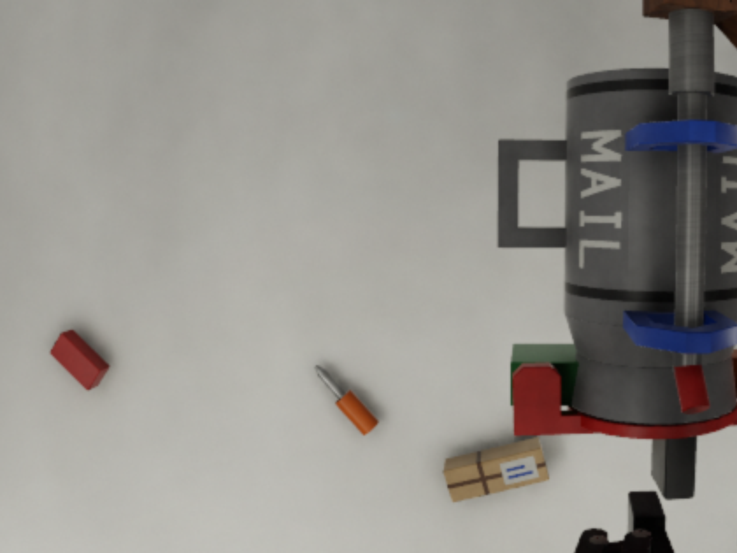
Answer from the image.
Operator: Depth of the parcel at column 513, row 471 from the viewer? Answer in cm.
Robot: 45.2
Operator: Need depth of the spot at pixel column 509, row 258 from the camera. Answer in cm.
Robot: 46.1
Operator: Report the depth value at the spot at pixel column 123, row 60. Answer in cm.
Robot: 49.2
